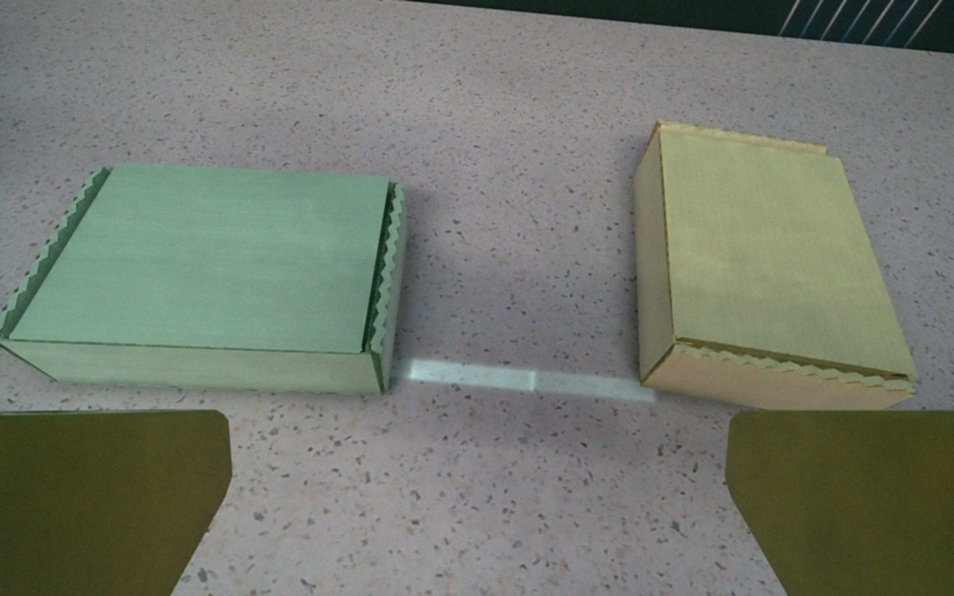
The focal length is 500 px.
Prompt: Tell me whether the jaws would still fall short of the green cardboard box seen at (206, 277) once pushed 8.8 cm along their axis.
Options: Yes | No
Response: Yes

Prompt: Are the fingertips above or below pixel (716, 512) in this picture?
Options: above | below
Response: above

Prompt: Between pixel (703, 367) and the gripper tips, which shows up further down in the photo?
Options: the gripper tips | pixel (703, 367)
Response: the gripper tips

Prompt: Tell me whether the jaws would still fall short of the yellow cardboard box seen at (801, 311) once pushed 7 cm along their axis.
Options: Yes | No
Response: Yes

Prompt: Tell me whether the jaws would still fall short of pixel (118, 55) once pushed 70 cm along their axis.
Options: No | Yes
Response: No

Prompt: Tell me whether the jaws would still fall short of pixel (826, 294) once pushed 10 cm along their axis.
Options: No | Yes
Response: Yes

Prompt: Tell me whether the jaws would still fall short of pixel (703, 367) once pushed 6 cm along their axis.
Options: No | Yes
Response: Yes

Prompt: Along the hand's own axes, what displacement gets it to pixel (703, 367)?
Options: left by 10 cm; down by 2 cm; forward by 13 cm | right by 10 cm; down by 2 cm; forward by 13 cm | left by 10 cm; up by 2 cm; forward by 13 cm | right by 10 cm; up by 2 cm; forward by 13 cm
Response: right by 10 cm; down by 2 cm; forward by 13 cm

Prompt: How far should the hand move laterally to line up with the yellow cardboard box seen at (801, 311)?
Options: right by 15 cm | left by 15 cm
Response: right by 15 cm

